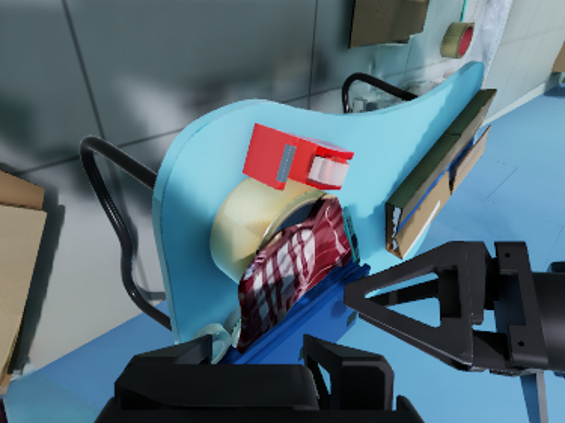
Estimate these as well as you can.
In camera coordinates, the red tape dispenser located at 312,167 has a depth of 23.9 cm.
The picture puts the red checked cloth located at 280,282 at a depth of 22.0 cm.
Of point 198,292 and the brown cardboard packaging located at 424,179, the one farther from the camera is the brown cardboard packaging located at 424,179.
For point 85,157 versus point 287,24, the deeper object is point 287,24.
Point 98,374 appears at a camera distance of 45.1 cm.
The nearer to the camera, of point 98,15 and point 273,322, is point 273,322.
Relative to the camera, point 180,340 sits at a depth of 25.8 cm.
